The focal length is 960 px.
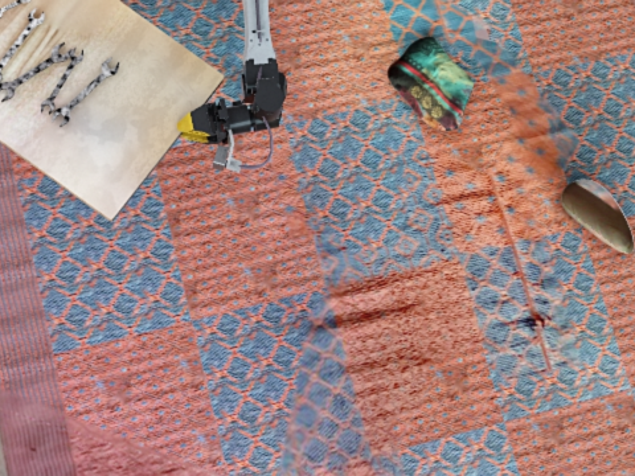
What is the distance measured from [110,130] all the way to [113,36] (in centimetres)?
19.8

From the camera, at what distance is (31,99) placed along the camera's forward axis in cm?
184.7

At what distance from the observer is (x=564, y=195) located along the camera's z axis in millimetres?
2296

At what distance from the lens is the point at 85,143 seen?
1847 millimetres

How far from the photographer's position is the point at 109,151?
185.1 cm

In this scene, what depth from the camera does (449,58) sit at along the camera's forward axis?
2325 millimetres

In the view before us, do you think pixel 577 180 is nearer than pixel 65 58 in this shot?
No

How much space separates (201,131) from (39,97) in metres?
0.324

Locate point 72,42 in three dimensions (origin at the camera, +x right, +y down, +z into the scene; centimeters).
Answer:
(-48.7, -38.7, 188.6)

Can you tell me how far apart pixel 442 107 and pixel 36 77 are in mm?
945

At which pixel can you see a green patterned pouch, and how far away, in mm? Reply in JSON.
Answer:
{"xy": [445, 83], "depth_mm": 2297}

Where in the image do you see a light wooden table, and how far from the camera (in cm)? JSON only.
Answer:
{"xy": [144, 86], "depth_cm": 189.2}

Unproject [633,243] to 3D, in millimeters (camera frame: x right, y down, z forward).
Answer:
(740, 14, 2280)

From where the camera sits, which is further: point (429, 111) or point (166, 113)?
point (429, 111)

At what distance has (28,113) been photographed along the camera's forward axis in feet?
6.037

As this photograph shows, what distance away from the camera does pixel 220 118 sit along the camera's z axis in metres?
1.860

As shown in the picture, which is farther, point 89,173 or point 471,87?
point 471,87

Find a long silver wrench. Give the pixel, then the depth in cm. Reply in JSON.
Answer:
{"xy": [54, 58], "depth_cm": 186.6}

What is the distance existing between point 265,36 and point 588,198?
0.888 metres

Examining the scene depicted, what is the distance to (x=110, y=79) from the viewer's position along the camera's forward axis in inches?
74.14
